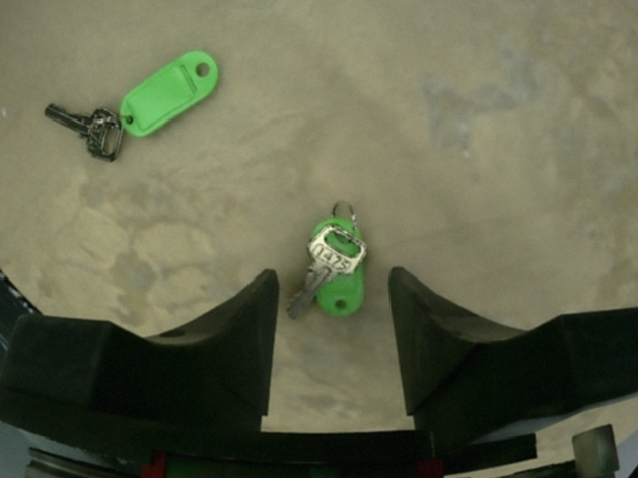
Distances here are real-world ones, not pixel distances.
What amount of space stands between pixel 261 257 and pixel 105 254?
86 mm

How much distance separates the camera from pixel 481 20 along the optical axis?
120 millimetres

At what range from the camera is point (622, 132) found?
0.425 feet

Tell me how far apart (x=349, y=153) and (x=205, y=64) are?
7.1 centimetres

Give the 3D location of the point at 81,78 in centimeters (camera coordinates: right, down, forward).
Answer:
(-11.2, -7.6, 13.6)

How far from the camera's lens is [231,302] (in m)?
0.108

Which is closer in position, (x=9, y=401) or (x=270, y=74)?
(x=9, y=401)

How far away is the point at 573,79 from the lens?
4.89 inches

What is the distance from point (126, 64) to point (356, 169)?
0.371ft

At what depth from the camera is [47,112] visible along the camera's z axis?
14.0 centimetres

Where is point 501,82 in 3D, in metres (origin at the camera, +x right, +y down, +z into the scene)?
(0.075, -0.066, 0.129)

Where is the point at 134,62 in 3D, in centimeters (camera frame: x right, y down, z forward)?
(-8.1, -7.8, 13.3)

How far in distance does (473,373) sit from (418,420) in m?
0.058

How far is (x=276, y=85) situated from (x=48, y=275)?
17.3 cm

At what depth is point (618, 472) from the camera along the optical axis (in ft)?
0.770

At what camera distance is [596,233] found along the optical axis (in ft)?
0.494

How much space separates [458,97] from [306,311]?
120 millimetres

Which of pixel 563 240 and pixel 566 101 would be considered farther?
pixel 563 240

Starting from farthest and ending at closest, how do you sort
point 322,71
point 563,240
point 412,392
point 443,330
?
point 563,240, point 322,71, point 412,392, point 443,330

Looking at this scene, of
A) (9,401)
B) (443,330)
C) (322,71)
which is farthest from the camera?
(322,71)

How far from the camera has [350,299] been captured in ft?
0.551

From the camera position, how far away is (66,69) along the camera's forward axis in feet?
0.439

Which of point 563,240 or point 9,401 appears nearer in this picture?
point 9,401
